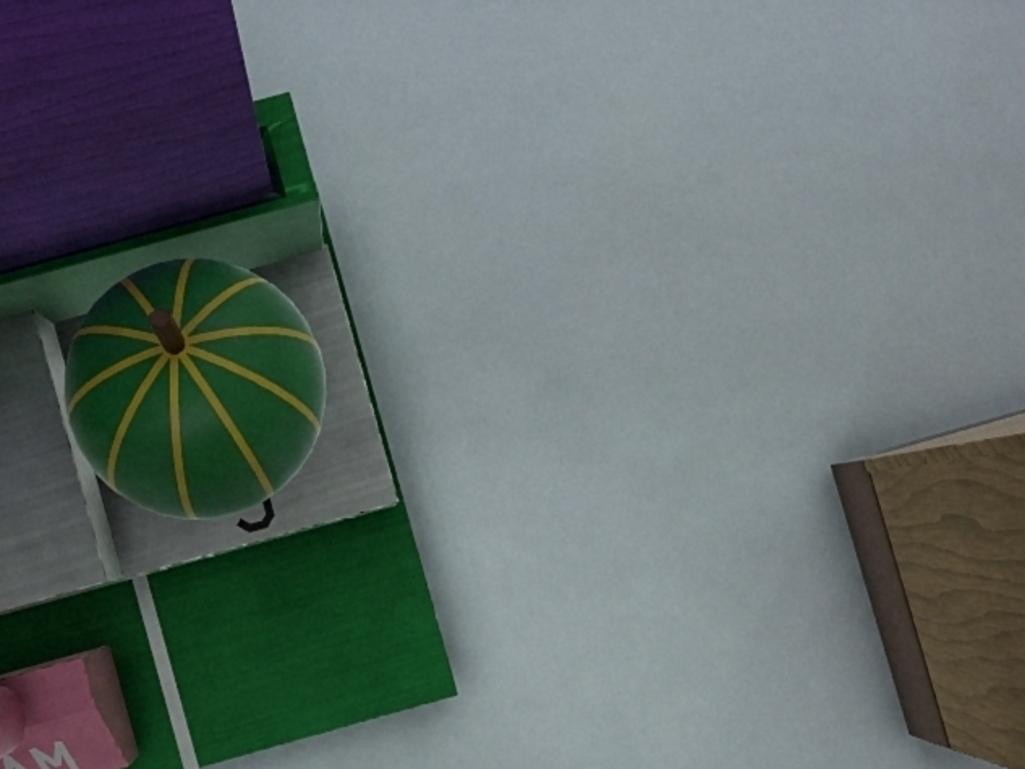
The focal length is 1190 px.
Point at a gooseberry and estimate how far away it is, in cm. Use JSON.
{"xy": [153, 420], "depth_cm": 16.4}
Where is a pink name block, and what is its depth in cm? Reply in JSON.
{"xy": [41, 732], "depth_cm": 22.4}
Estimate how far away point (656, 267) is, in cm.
26.2
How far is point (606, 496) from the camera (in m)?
0.261
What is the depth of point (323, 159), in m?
0.262
